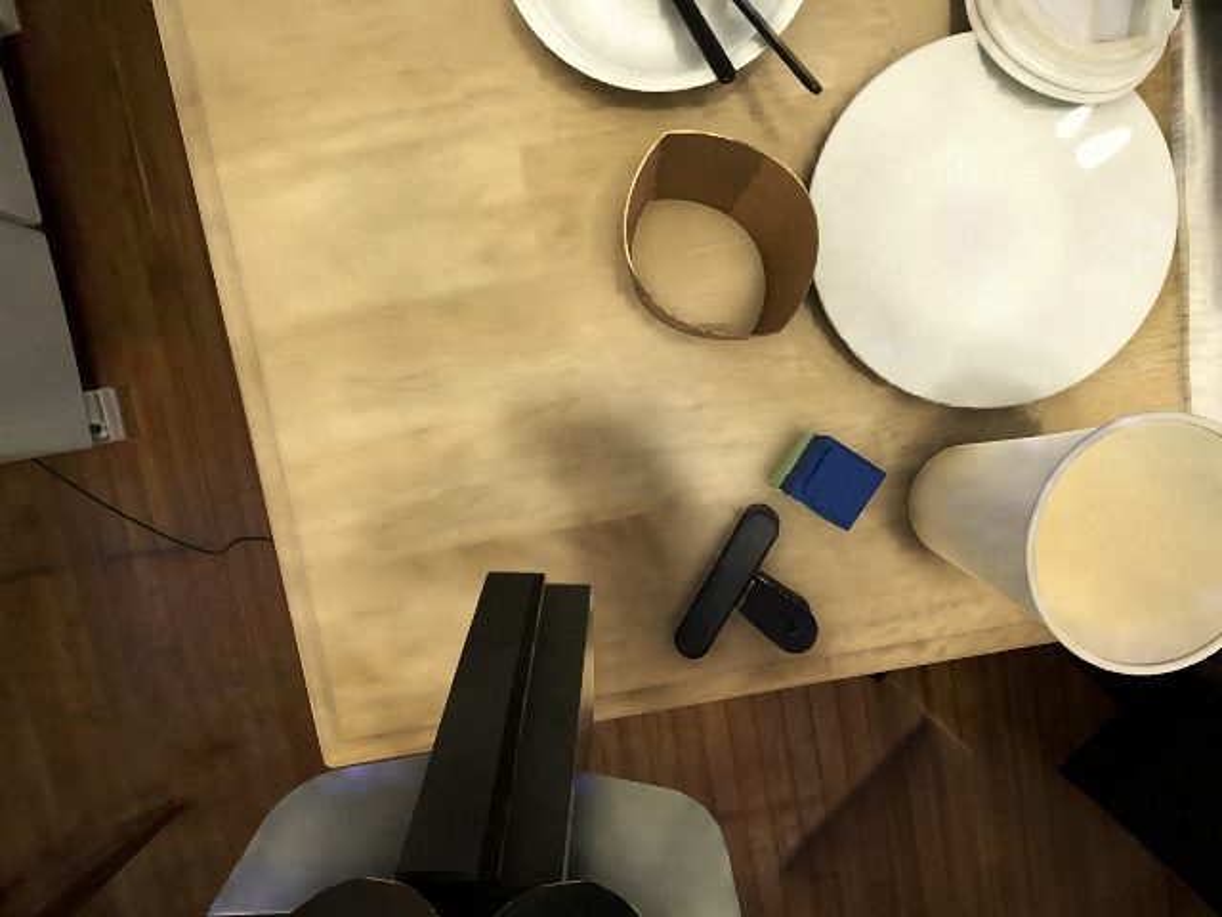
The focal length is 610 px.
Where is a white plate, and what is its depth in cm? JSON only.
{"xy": [980, 203], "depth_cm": 29.7}
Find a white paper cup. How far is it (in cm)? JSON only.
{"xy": [1077, 524], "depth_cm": 27.9}
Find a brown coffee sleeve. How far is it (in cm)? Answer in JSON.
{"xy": [785, 251], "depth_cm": 27.5}
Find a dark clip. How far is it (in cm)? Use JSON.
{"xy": [736, 560], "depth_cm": 30.3}
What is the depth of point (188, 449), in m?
1.216
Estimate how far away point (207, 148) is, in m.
0.305
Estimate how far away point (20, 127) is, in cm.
111.8
